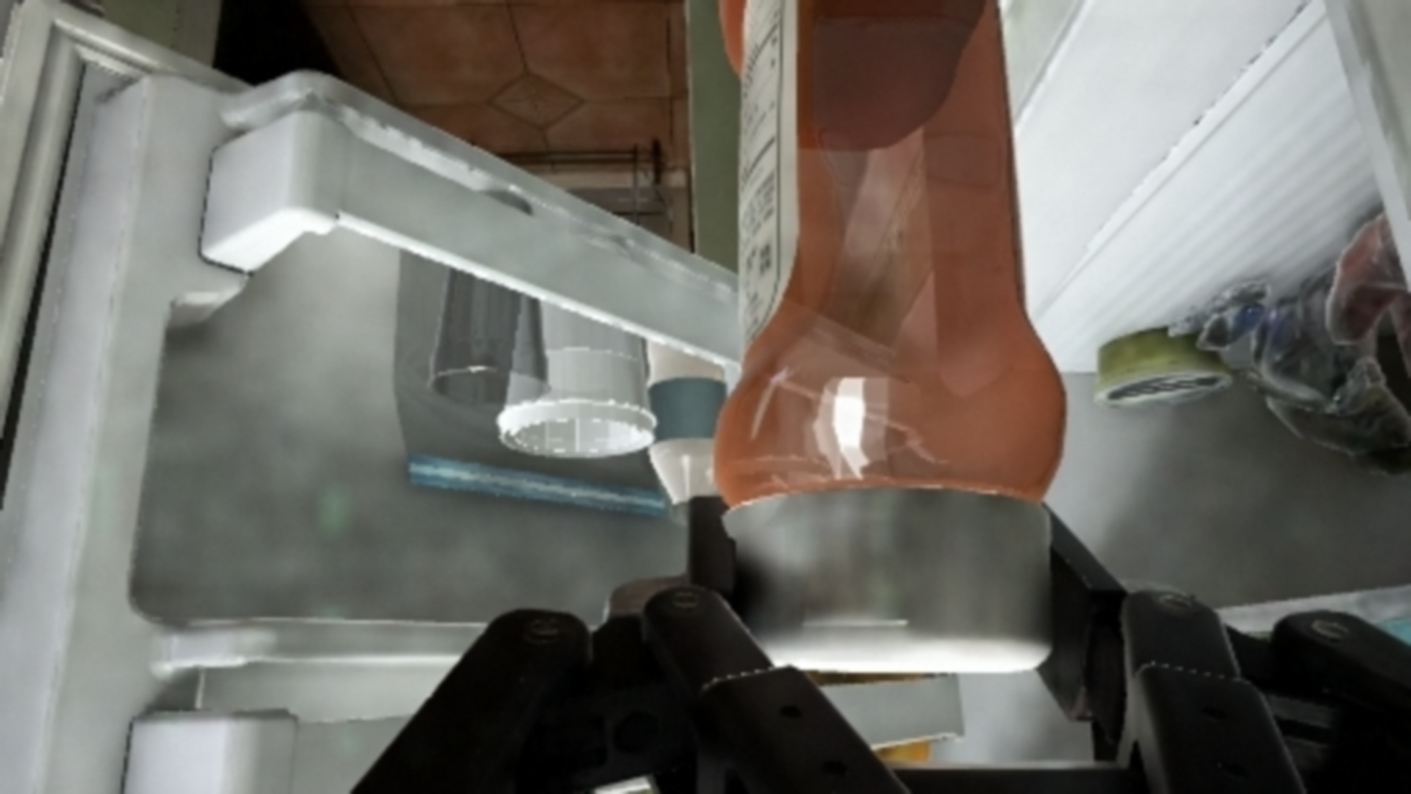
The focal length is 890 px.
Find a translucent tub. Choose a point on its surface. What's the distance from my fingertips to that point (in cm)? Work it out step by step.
Where the fingertips would meet: at (859, 535), depth: about 16.9 cm
Translucent tub: at (536, 436), depth: about 55.6 cm
Forward = object depth - fingertip depth = 55.6 - 16.9 = 38.7 cm
Right of the fingertips: about -13.4 cm
Down from the fingertips: about -0.1 cm
Total distance = sqrt(forward^2 + right^2 + down^2) = sqrt(38.7^2 + (-13.4)^2 + (-0.1)^2) = 41.0 cm
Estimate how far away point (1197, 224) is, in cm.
62.7
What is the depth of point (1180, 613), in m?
0.117
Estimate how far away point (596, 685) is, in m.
0.111
